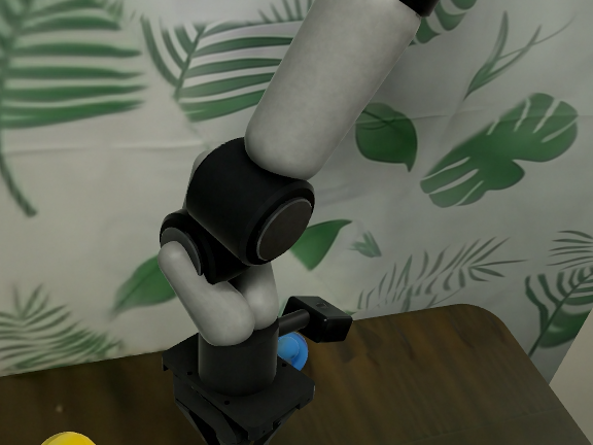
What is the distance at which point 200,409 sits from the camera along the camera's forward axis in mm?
567

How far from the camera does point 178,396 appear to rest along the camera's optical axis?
580 millimetres

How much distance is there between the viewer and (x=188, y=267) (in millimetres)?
509

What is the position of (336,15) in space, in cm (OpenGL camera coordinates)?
(2.2, 11.5, -43.6)

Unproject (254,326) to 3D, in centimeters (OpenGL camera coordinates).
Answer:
(-2.9, -7.1, -53.9)

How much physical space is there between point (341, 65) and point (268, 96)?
4.9 centimetres

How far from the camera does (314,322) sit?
605 millimetres

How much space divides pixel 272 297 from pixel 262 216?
0.103 m

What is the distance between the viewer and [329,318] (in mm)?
604

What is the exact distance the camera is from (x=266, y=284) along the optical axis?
541 millimetres

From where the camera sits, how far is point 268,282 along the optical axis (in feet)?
1.782

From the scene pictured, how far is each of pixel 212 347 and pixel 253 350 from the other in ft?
0.093

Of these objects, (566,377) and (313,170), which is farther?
(566,377)

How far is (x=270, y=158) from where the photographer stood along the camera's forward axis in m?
0.460

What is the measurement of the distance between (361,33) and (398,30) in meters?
0.022

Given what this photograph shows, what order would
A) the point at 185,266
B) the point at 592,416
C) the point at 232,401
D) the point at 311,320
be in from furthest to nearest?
the point at 592,416
the point at 311,320
the point at 232,401
the point at 185,266

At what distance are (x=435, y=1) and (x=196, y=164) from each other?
0.177 metres

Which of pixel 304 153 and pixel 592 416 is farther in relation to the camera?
pixel 592 416

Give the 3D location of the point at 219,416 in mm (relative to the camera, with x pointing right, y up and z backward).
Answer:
(-54, -137, -554)

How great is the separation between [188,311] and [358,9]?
0.225 metres

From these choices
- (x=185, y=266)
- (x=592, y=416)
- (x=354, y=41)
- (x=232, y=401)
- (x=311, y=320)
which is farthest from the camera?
(x=592, y=416)

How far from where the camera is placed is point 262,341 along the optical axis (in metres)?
0.533
